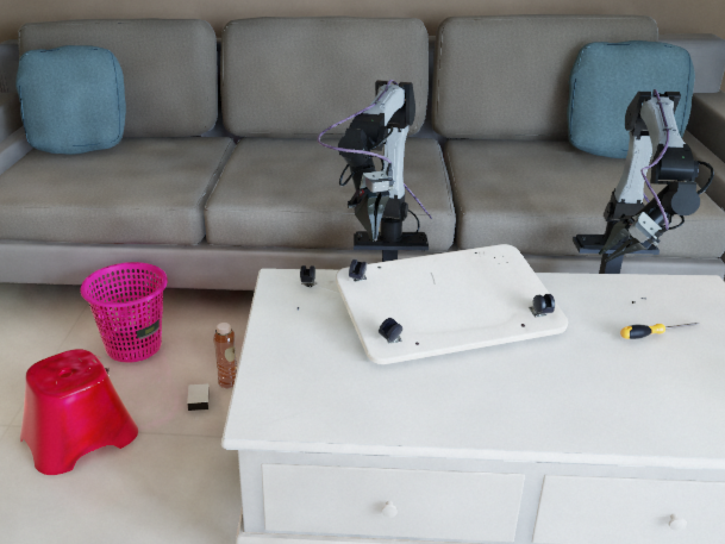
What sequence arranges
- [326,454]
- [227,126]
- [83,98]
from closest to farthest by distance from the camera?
[326,454]
[83,98]
[227,126]

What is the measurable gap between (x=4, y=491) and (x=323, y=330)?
0.938 metres

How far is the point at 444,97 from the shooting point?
9.142ft

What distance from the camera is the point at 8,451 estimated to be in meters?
1.939

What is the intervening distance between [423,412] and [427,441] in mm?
83

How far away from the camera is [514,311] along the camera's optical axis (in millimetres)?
1759

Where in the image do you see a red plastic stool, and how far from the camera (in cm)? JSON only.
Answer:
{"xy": [79, 386], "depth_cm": 185.5}

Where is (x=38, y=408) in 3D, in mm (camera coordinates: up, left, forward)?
(-357, 841, 1835)

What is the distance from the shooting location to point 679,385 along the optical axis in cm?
160.7

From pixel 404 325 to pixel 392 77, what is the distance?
1362 mm

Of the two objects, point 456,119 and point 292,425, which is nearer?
point 292,425

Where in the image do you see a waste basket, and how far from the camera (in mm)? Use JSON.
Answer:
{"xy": [145, 339], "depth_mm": 2346}

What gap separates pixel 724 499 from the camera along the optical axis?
4.864ft

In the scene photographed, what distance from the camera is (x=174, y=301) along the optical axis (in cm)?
264.8

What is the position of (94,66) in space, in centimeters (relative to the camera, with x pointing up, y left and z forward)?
(76.8, 99.7, 263.8)

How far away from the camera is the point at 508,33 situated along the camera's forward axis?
8.897 ft

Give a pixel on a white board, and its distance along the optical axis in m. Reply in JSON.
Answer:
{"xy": [443, 283], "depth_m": 1.801}

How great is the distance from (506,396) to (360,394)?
29.8 cm

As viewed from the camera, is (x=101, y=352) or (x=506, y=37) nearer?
(x=101, y=352)

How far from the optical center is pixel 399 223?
2.082 m
